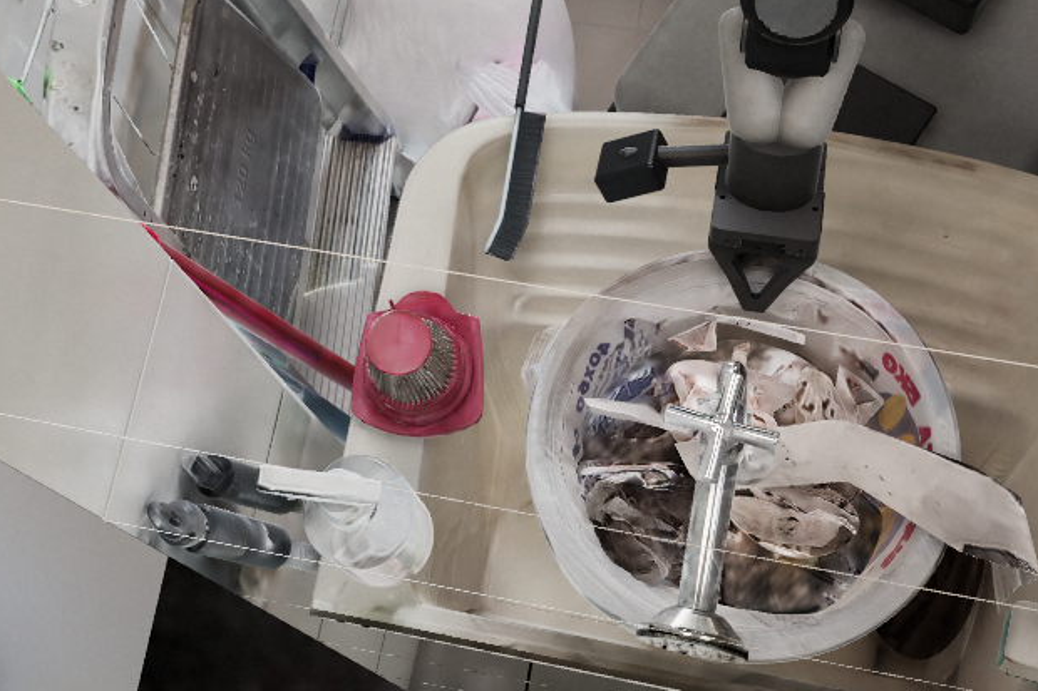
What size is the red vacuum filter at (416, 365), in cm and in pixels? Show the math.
Real size ≈ 11.4 cm
Edges: (416, 291), (416, 438)
Size in pixels = 438 − 291 = 147 px
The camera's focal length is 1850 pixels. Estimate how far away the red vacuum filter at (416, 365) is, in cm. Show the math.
Depth = focal length × real size ÷ size in pixels = 1850 × 11.4 ÷ 147 = 143.5 cm
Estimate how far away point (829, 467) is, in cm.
116.8
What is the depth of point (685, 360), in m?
1.247
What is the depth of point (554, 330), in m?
1.242
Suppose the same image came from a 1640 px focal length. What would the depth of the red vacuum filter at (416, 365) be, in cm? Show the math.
Depth = focal length × real size ÷ size in pixels = 1640 × 11.4 ÷ 147 = 127.2 cm
